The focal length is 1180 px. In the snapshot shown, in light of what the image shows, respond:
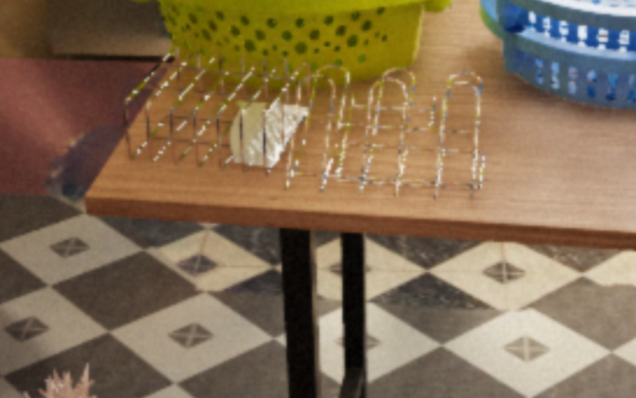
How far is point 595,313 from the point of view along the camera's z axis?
2.006 m

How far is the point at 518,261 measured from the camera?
2147mm

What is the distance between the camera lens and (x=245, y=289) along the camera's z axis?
6.891 feet

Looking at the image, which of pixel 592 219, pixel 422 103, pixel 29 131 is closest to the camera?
pixel 592 219

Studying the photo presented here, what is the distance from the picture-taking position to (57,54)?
224.3 centimetres

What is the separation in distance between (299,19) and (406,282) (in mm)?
1072

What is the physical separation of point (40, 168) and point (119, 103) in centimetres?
22.9

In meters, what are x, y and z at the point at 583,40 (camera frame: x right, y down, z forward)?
(0.240, -0.144, 1.056)

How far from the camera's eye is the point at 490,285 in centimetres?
208.7

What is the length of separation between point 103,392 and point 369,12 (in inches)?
38.87

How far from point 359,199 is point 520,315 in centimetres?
111.0

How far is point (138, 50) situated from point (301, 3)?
120.2 cm

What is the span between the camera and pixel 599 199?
950 mm

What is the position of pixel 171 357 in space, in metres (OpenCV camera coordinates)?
(-0.238, 0.258, 1.945)

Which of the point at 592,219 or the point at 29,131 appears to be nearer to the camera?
the point at 592,219

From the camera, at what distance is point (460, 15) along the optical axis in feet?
4.233

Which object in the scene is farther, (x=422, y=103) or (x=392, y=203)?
(x=422, y=103)

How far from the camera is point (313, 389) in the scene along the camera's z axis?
4.062ft

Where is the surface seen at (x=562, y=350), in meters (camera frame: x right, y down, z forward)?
(0.403, 0.250, 1.922)

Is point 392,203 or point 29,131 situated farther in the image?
point 29,131

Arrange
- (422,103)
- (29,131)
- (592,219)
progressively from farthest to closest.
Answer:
(29,131), (422,103), (592,219)

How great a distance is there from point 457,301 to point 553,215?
113.1cm

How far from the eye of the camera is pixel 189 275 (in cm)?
214.4
